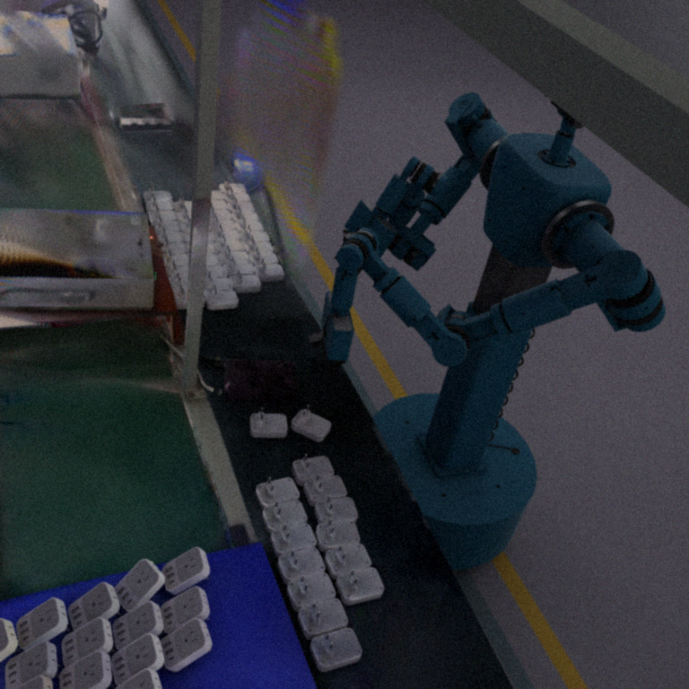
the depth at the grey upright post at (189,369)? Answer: The camera depth at the grey upright post at (189,369) is 6.0 ft.
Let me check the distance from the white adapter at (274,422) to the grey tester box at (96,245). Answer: The straight-line distance between the white adapter at (274,422) and the grey tester box at (96,245) is 2.0 ft.
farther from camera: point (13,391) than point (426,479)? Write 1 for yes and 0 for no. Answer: 0
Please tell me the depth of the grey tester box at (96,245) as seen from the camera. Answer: The grey tester box at (96,245) sits 6.2 ft from the camera.
